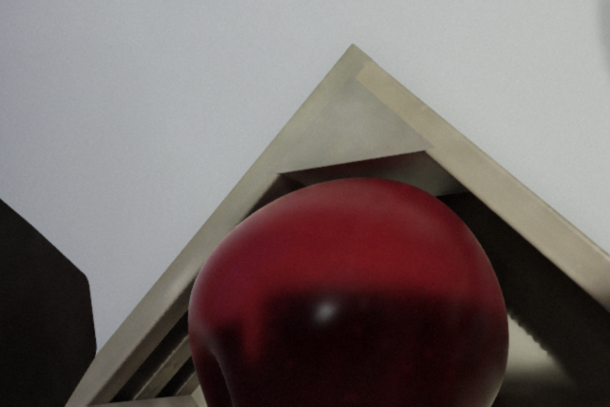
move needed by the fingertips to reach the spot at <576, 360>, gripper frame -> 6.3cm to the right, 5.5cm down and 7.9cm forward from the fingertips.
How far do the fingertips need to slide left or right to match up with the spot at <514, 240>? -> Best guess: 5.0cm to the right.
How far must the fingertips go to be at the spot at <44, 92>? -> It's 26.3cm.
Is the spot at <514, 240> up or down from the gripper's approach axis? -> In the gripper's own frame, the vertical direction toward the spot at <514, 240> is down.
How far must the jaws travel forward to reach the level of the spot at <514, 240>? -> Roughly 10.1cm.
